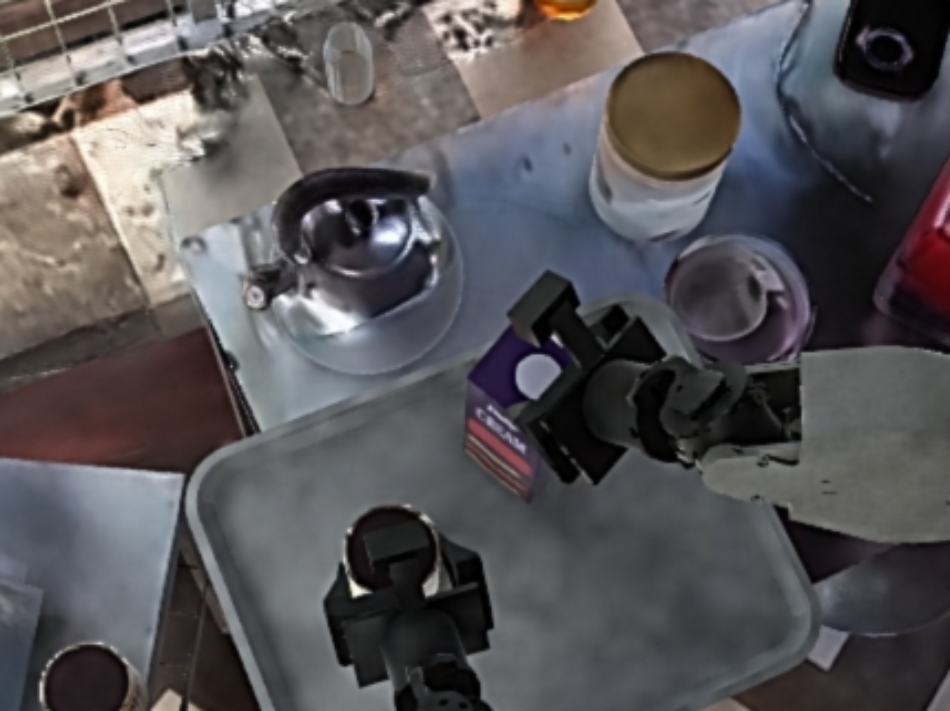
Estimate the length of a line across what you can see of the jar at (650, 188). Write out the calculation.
Physical size ≈ 11.9 cm
Opposite edges: (591, 168), (706, 208)
Apparent size = √((706 − 591)² + (208 − 168)²) = 122 px
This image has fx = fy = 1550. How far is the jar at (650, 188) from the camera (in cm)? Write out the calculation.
Depth = focal length × physical size ÷ apparent size = 1550 × 11.9 ÷ 122 = 151.2 cm
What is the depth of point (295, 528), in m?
1.283
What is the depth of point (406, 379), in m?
1.315
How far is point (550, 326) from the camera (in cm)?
100.6
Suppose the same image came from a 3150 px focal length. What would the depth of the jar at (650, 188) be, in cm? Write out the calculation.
Depth = focal length × physical size ÷ apparent size = 3150 × 11.9 ÷ 122 = 307.3 cm
